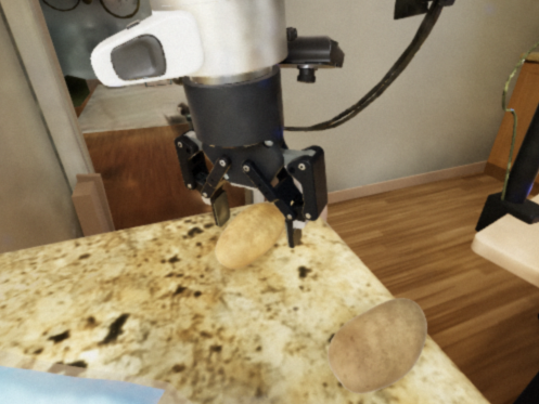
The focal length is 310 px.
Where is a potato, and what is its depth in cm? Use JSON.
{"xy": [230, 250], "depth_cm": 29.6}
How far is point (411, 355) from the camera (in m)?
0.199
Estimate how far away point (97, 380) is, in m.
0.144
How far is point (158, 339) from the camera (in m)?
0.246
